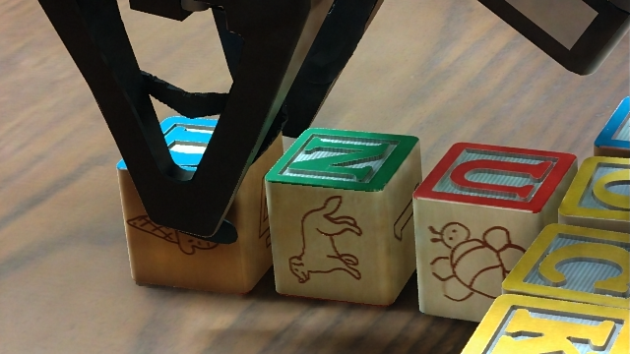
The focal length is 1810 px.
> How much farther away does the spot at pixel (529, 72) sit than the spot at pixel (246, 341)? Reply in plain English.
From the camera, the spot at pixel (529, 72) is more distant than the spot at pixel (246, 341) by 12.8 cm.
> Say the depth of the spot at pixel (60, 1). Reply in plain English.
Looking through the camera, the spot at pixel (60, 1) is about 37.4 cm away.
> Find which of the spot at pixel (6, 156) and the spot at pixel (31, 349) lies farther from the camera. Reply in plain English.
Of the spot at pixel (6, 156) and the spot at pixel (31, 349), the camera is farther from the spot at pixel (6, 156).
